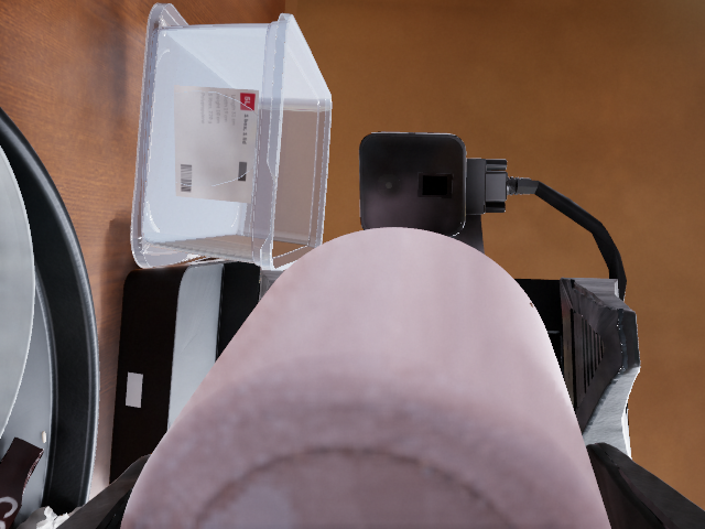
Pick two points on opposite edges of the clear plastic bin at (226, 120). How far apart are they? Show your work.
Actual size ≈ 16.5 cm
Opposite edges: (230, 259), (250, 23)
Size in pixels = √((250 − 230)² + (259 − 23)²) = 237 px
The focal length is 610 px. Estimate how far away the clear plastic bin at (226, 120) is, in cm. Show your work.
Depth = focal length × actual size / size in pixels = 610 × 16.5 / 237 = 42.5 cm
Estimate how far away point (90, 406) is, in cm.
35.5
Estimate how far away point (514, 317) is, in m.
0.101
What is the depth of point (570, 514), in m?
0.060
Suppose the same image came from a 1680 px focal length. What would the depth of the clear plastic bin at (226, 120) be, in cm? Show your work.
Depth = focal length × actual size / size in pixels = 1680 × 16.5 / 237 = 117.0 cm
